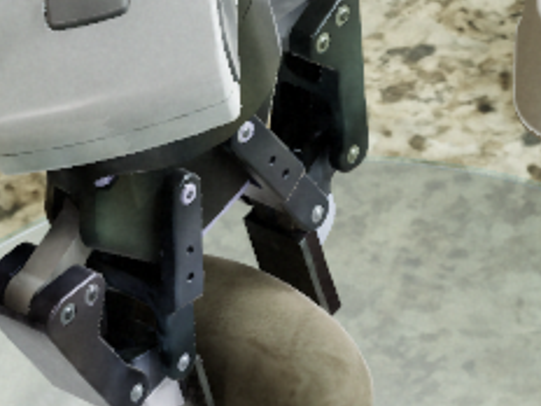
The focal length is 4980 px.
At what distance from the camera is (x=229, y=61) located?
4.081 ft

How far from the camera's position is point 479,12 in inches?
68.74

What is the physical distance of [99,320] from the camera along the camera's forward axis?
4.416 ft

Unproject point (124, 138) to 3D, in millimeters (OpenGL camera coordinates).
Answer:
(-36, 16, -1239)

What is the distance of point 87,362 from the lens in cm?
134.8

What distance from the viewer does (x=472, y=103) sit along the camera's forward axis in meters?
1.707

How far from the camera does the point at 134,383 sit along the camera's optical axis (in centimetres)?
136.9

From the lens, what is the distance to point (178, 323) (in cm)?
137.6

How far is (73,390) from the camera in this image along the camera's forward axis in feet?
4.510

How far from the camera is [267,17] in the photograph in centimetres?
132.9
